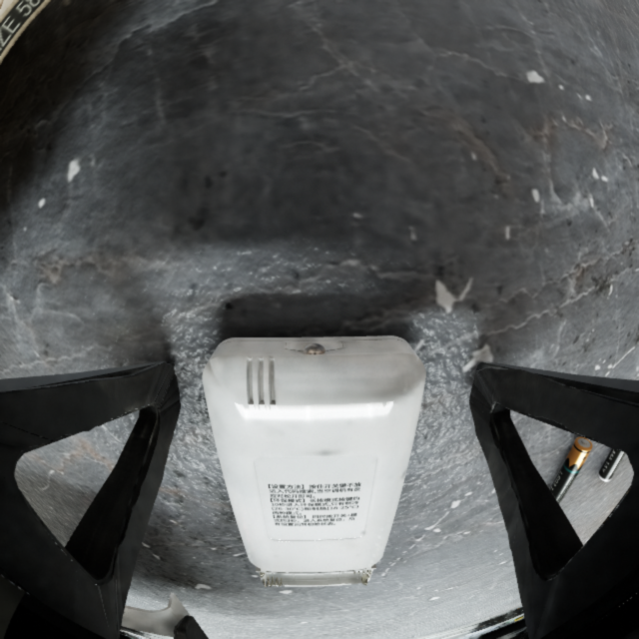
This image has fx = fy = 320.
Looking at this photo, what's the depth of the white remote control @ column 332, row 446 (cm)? 7.3 cm
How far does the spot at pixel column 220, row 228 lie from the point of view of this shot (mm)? 74 mm
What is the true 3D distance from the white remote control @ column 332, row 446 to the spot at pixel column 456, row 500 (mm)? 83 mm
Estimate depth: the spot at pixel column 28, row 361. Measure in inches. 3.3 in
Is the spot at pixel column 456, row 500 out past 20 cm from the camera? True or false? false
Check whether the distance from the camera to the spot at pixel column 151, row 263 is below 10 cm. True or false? true
